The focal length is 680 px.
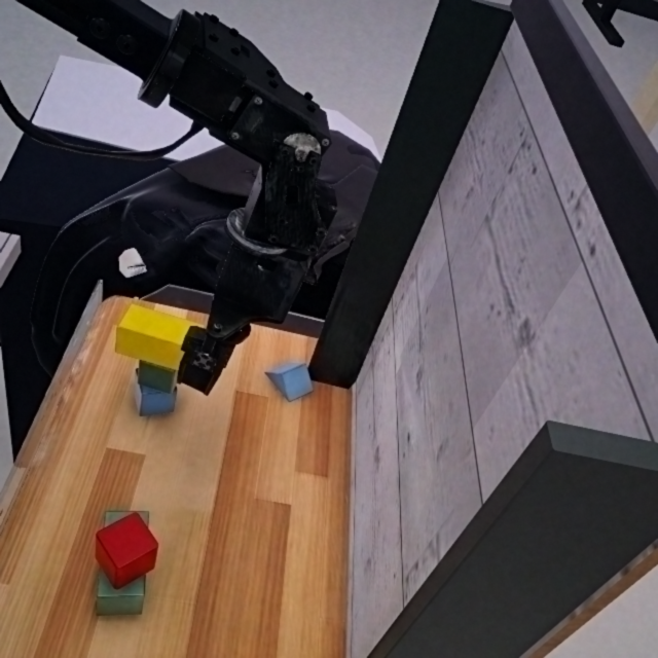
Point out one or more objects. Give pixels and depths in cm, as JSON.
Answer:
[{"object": "green arch block", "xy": [129, 604], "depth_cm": 43.5}, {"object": "red cube", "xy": [120, 539], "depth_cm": 42.2}, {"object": "blue block", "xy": [294, 373], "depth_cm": 61.3}]

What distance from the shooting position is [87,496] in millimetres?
500

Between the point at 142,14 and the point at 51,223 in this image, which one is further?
the point at 51,223

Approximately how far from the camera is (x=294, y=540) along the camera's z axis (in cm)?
51.6

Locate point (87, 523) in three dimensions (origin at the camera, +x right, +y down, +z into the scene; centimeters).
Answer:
(-17.1, 13.9, 48.5)

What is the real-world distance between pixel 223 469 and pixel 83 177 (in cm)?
47.8

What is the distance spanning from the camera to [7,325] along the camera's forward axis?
868 mm

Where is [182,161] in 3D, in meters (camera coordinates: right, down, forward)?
(-0.174, -0.199, 0.811)

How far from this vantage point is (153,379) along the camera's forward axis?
0.536 m

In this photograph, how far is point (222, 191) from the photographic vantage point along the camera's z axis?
790mm

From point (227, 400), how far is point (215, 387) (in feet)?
0.058

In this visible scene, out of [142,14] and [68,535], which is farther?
[68,535]

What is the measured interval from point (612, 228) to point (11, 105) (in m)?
0.263

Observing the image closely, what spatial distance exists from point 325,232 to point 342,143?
27.73 inches

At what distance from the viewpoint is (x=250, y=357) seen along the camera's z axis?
638 millimetres

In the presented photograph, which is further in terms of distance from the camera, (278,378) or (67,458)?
(278,378)

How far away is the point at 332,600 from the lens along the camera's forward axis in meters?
0.490

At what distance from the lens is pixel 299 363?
62.5cm
